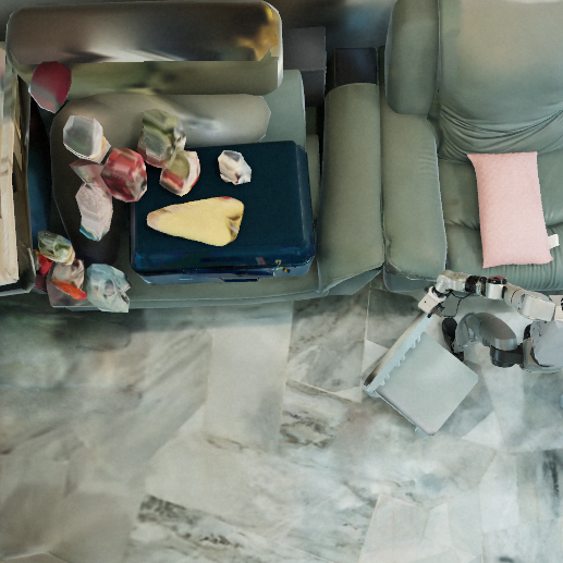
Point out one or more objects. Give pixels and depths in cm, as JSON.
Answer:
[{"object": "pink pillow", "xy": [517, 241], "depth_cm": 309.0}, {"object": "yellow wedge", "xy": [193, 219], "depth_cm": 286.4}]

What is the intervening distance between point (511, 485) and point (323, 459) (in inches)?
30.28

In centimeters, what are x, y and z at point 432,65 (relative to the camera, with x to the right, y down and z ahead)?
(53.6, -76.3, 297.0)

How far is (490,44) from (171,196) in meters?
1.21

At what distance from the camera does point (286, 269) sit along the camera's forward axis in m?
2.97

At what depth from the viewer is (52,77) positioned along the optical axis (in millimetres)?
2717

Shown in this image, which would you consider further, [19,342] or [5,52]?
[19,342]

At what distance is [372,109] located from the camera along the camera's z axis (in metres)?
3.17

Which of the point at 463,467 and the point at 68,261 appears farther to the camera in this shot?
the point at 463,467

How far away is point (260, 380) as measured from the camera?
3.55m

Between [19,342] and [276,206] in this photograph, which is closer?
[276,206]

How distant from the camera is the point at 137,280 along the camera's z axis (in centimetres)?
319.2

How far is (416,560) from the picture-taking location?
339.0 cm

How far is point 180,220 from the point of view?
2862 millimetres

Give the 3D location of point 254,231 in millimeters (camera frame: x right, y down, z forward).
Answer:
(-93, -171, 2874)

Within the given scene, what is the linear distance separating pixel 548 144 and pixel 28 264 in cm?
199.9

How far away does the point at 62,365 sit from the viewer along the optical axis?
3579mm

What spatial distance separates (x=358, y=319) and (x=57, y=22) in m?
1.68
